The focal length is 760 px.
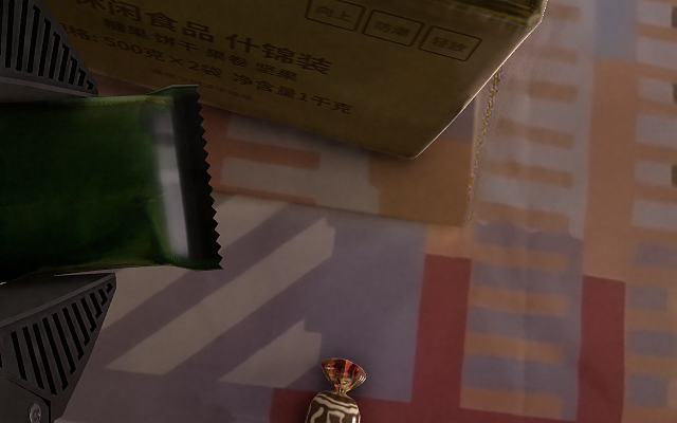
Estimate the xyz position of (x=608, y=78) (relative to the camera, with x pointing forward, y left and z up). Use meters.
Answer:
(0.432, -0.153, 0.075)

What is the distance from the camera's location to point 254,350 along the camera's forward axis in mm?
366

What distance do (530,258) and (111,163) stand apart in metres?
0.265

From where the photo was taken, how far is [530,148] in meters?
0.414

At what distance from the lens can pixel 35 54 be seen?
0.166m

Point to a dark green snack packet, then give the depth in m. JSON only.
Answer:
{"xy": [113, 168], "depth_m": 0.190}

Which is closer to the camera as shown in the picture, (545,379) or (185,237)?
(185,237)

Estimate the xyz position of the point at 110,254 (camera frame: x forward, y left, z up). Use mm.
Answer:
(193, 58, -11)

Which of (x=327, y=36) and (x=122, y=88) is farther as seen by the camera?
(x=122, y=88)

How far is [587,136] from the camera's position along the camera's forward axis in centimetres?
42.2

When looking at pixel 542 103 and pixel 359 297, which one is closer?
pixel 359 297

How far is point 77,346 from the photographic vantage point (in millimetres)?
179

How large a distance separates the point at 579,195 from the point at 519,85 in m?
0.069

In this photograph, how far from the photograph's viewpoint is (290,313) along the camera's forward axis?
0.372 m

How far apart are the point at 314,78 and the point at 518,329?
16.9 centimetres

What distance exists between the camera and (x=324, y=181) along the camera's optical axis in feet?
1.280

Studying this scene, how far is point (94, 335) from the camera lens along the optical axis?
0.613 feet
